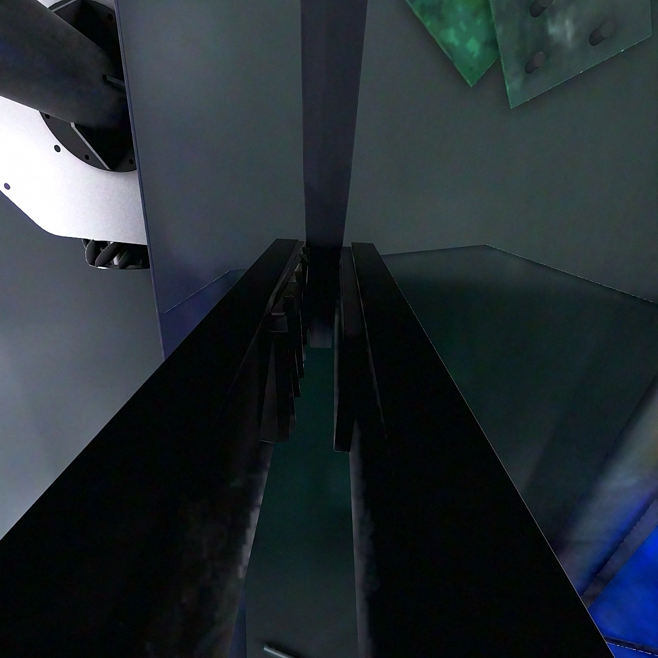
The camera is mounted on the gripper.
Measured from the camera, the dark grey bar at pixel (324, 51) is 5.0 cm away.
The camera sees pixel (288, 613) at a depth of 30.3 cm.
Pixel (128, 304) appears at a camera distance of 96.6 cm.
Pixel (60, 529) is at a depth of 1.5 cm.
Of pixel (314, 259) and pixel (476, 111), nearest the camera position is pixel (314, 259).
